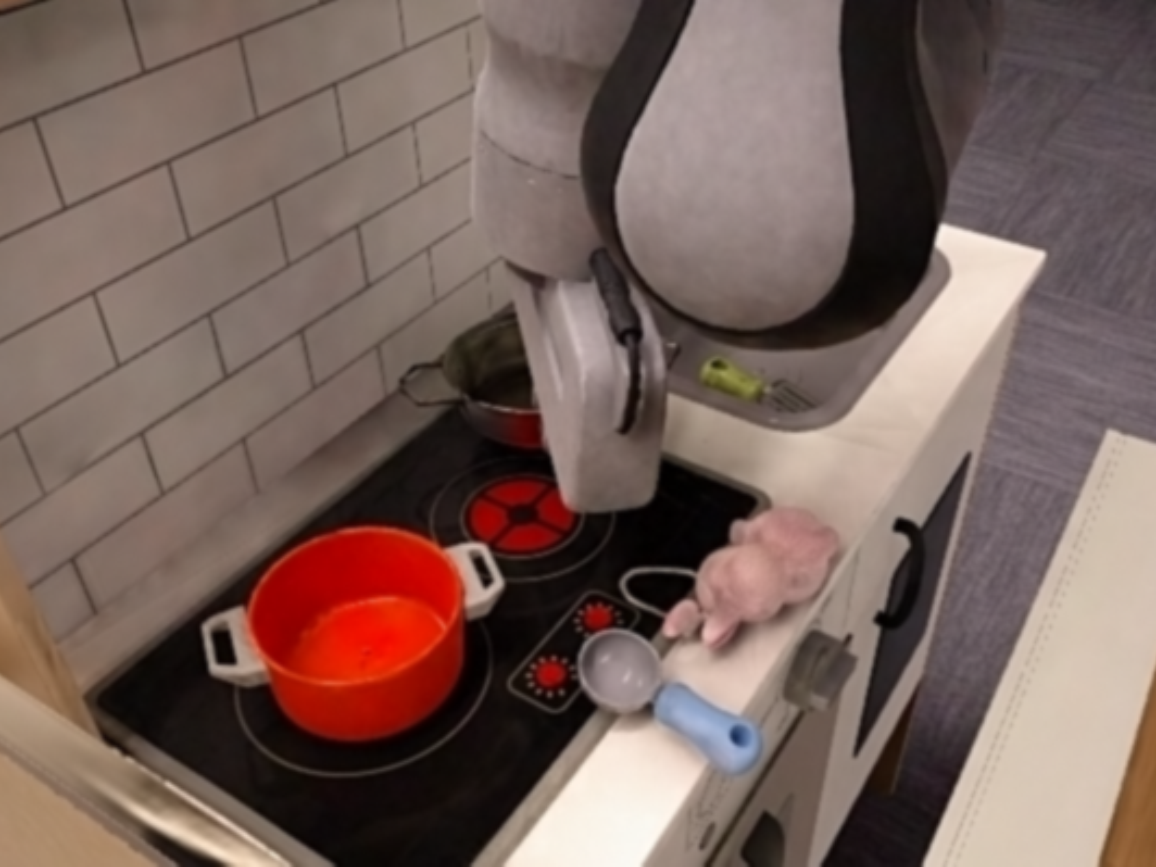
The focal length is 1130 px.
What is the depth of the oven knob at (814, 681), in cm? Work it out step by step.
Actual size ~ 3.8 cm
Edges: (801, 708), (836, 638)
Size in the image = sqrt((836 - 801)**2 + (708 - 638)**2) = 78 px
Distance from the camera = focal length * actual size / size in the image = 1130 * 3.8 / 78 = 55.1 cm
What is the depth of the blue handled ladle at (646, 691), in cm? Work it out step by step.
Actual size ~ 8.4 cm
Edges: (584, 643), (749, 770)
Size in the image = sqrt((749 - 584)**2 + (770 - 643)**2) = 208 px
Distance from the camera = focal length * actual size / size in the image = 1130 * 8.4 / 208 = 45.6 cm
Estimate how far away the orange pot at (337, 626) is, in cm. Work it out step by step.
Actual size ~ 8.8 cm
Edges: (294, 721), (393, 528)
Size in the image = sqrt((393 - 294)**2 + (721 - 528)**2) = 217 px
Distance from the camera = focal length * actual size / size in the image = 1130 * 8.8 / 217 = 45.8 cm
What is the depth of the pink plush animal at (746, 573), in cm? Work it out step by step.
Actual size ~ 8.7 cm
Edges: (660, 615), (836, 531)
Size in the image = sqrt((836 - 660)**2 + (615 - 531)**2) = 195 px
Distance from the camera = focal length * actual size / size in the image = 1130 * 8.7 / 195 = 50.4 cm
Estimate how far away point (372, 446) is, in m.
0.601
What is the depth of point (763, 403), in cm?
70.9
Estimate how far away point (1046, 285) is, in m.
1.945
